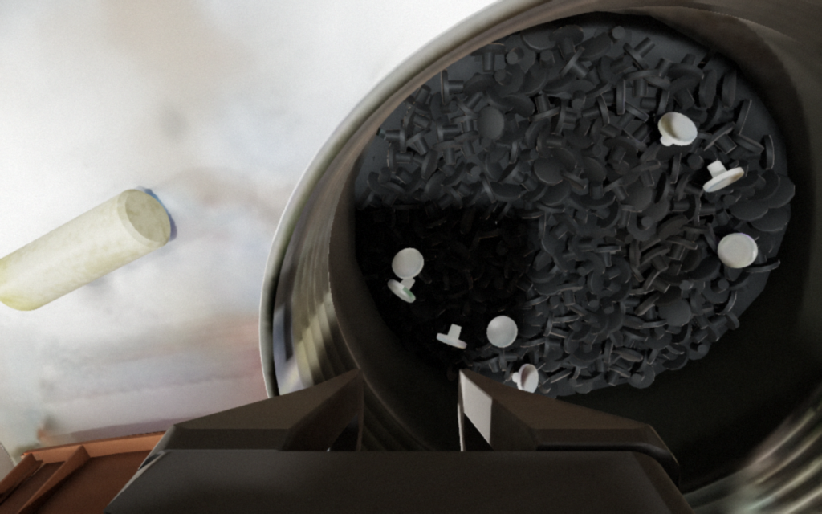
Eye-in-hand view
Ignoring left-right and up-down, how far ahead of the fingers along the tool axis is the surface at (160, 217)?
approximately 19 cm
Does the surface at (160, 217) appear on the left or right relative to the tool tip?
left
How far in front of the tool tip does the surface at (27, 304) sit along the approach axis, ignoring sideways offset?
approximately 19 cm
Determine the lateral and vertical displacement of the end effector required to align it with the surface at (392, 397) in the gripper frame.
1 cm to the left, 6 cm down
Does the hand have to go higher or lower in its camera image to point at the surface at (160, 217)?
up
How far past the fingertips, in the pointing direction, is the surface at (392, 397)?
approximately 9 cm
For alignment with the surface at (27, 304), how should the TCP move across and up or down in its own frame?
25 cm to the left, 4 cm down
